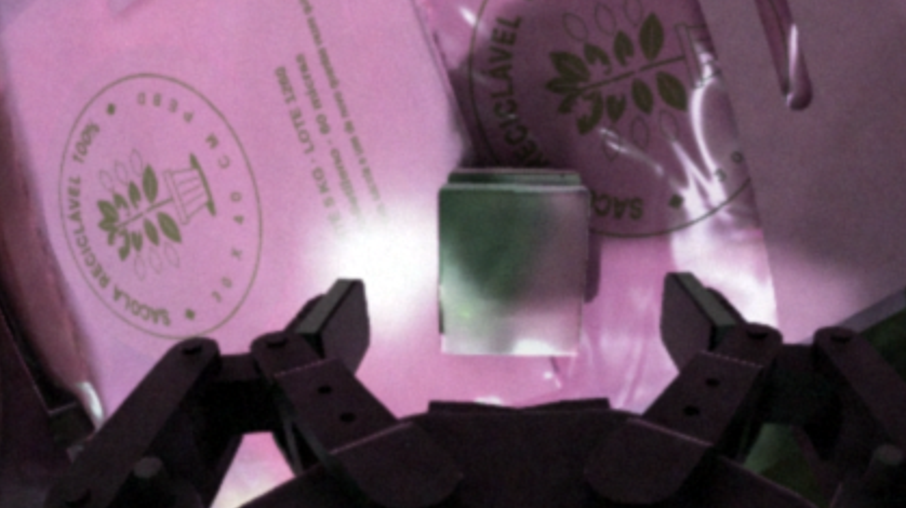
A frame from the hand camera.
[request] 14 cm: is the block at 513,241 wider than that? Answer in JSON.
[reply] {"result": false}
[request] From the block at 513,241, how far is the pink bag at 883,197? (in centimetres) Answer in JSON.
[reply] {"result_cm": 20.4}
